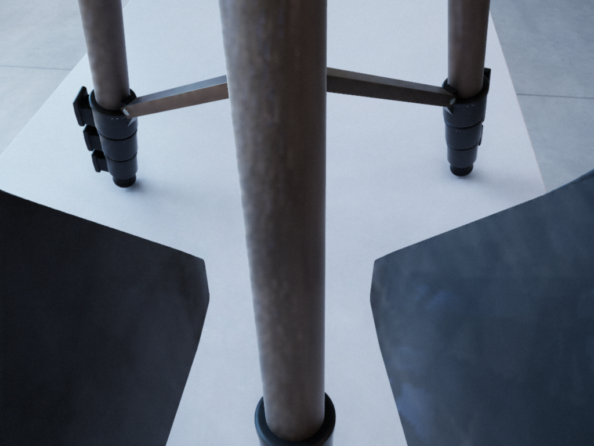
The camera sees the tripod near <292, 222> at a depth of 0.088m.
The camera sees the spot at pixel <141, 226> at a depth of 0.294m.
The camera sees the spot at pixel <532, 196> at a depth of 0.302m.
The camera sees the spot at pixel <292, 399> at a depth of 0.119m.
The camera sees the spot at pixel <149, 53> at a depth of 0.438m.
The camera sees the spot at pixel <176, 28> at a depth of 0.469m.
